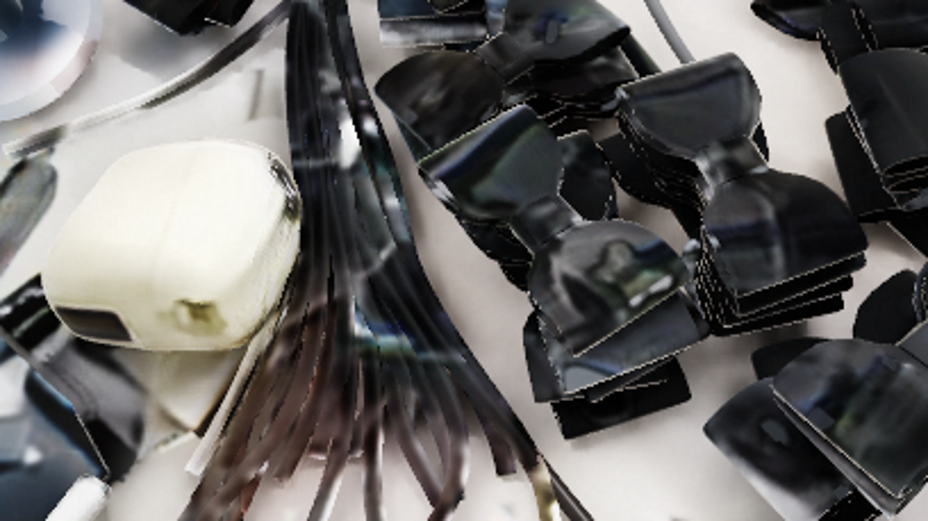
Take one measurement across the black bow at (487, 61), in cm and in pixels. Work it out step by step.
True size ≈ 6.4 cm
Edge pixels: (396, 115), (595, 0)
Size in the image = √((595 − 396)² + (115 − 0)²) = 230 px
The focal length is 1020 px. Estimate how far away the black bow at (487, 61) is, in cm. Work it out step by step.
Depth = focal length × true size / size in the image = 1020 × 6.4 / 230 = 28.4 cm
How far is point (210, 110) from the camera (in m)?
0.314
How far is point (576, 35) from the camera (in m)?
0.274
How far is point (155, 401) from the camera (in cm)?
25.7
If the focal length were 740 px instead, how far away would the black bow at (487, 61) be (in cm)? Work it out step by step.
Depth = focal length × true size / size in the image = 740 × 6.4 / 230 = 20.6 cm
